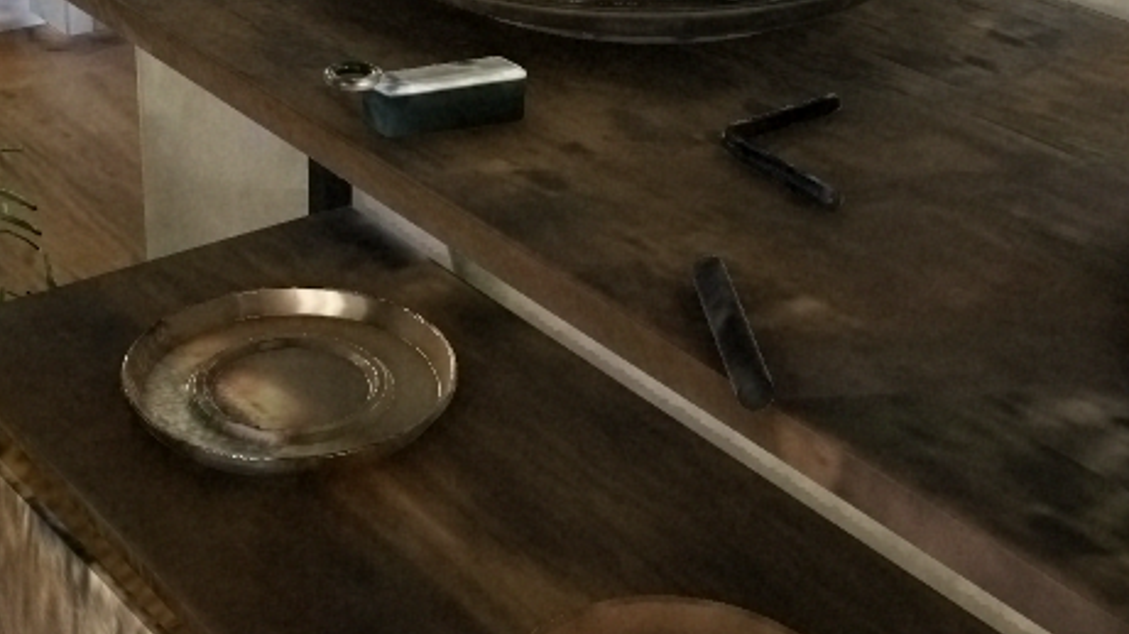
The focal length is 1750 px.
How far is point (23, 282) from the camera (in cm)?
206.6
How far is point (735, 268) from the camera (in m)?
0.539
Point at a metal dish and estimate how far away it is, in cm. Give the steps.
Pixel: (243, 410)
Edge pixels: (120, 381), (454, 381)
Size in the image = 454 - 120 = 334 px
Real size: about 20.4 cm
Distance = focal length * real size / size in the image = 1750 * 20.4 / 334 = 106.9 cm
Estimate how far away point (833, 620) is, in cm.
91.3
